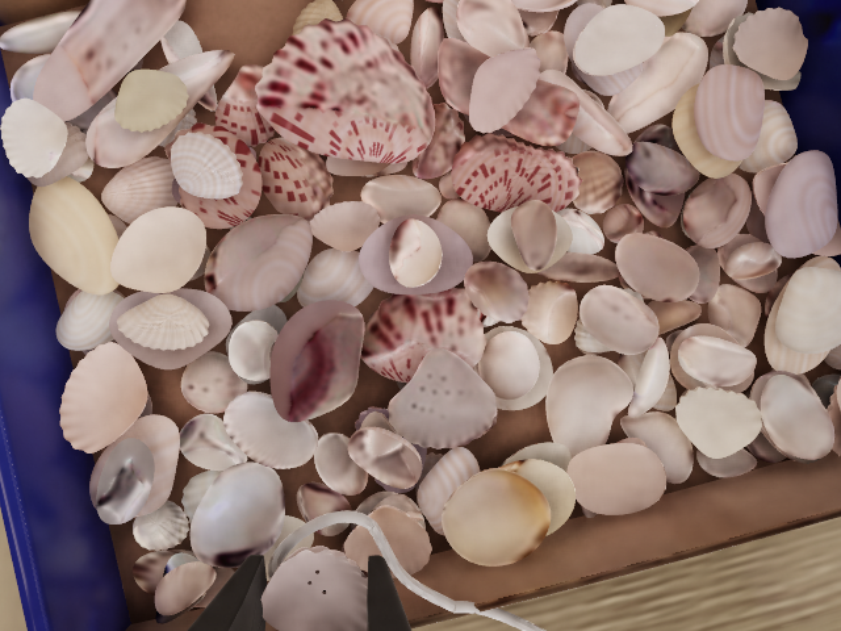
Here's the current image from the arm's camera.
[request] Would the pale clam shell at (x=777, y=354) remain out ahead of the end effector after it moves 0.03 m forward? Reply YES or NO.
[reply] YES
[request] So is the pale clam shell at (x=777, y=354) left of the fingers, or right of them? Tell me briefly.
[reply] Right, as far as I can tell.
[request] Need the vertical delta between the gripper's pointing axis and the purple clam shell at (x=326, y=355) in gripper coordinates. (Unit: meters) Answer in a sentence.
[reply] Offset is 0.018 m up.
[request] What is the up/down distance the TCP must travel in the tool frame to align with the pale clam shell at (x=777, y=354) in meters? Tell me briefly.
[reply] 0.017 m up.
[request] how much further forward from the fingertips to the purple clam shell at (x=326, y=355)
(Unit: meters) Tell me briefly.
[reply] Approx. 0.067 m.
